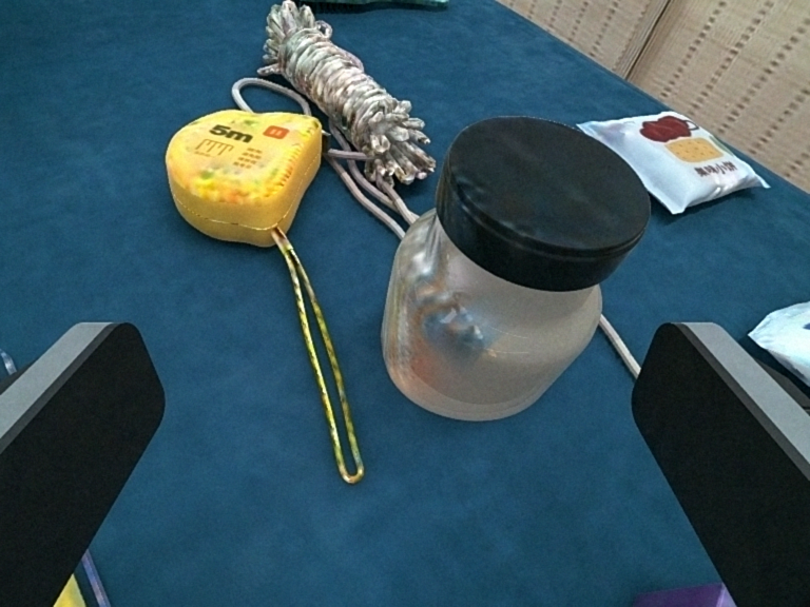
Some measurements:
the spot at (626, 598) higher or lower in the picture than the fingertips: lower
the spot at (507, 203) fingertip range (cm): 6.2
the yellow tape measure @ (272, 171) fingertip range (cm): 15.7
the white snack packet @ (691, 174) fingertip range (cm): 28.8
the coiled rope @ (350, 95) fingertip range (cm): 22.1
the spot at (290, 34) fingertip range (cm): 28.6
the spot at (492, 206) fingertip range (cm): 5.8
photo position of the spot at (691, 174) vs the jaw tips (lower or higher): higher
